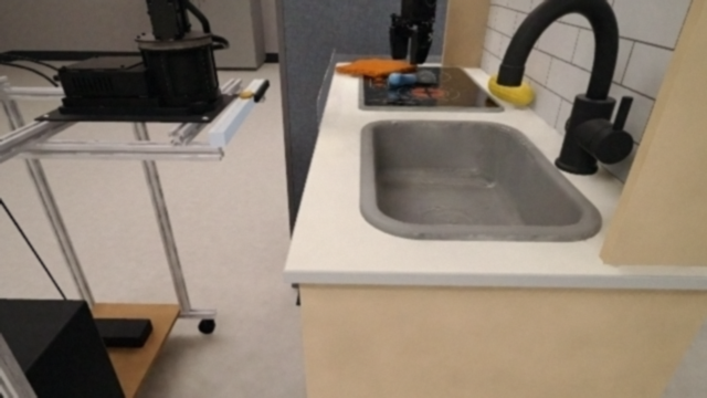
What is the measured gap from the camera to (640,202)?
232 mm

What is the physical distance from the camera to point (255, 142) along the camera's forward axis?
2301 millimetres

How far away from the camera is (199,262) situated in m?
1.346

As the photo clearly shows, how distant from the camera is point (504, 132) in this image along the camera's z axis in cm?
46.3

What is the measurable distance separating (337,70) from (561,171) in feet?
1.515

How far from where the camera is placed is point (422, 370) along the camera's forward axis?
0.302 metres

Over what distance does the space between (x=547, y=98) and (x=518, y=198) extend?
16.1 centimetres

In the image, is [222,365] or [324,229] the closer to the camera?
[324,229]

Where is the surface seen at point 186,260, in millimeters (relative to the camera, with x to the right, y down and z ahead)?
(-554, 203, 1355)

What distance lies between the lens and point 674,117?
0.208 meters

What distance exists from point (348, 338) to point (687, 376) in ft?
3.630

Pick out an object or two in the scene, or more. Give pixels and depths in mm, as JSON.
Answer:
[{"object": "blue-handled toy", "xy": [425, 75], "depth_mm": 641}, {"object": "orange cloth", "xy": [373, 65], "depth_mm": 716}, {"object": "tap spout", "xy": [604, 71], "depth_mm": 332}, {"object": "tap lever", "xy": [608, 144], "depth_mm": 321}]

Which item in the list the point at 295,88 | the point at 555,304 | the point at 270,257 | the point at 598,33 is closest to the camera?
the point at 555,304

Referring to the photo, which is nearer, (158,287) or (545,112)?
(545,112)

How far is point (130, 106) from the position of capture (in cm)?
55.4

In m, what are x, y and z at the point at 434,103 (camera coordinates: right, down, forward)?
(0.109, -0.128, 0.551)

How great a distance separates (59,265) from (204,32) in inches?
45.57

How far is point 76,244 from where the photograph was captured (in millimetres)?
1427
